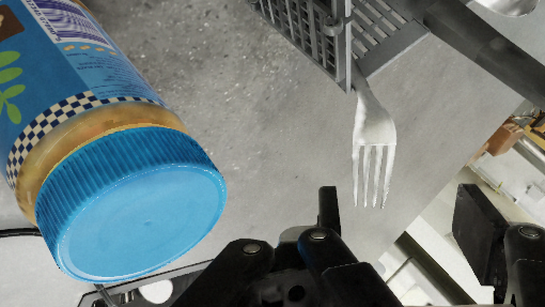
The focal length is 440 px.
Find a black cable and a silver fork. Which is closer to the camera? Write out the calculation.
Black cable: pixel (30, 231), depth ~ 31.2 cm
Silver fork: pixel (370, 112), depth ~ 23.1 cm
Depths: 23.1 < 31.2
Closer: silver fork
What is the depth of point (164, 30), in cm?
27.3
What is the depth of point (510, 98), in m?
1.000
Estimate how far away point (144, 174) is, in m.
0.156
